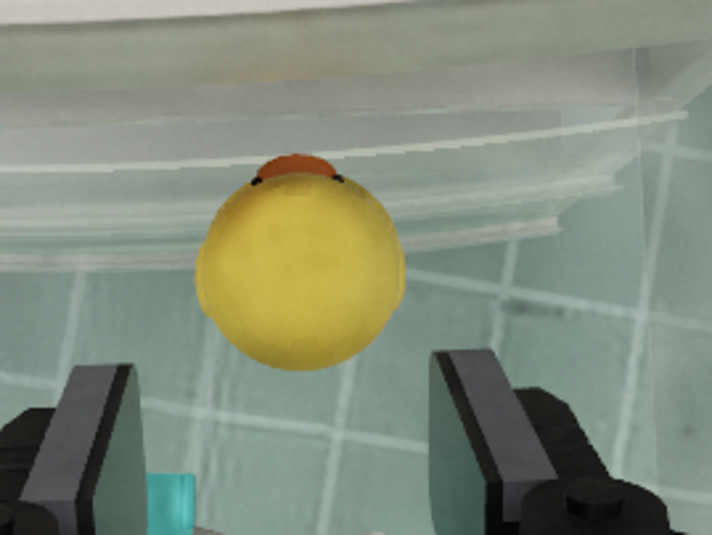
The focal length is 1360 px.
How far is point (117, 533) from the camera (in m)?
0.14
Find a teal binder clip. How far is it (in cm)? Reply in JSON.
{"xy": [168, 491], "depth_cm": 23.7}
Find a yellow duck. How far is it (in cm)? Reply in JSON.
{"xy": [303, 297], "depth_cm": 21.4}
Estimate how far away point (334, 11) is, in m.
0.16
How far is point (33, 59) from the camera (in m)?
0.17
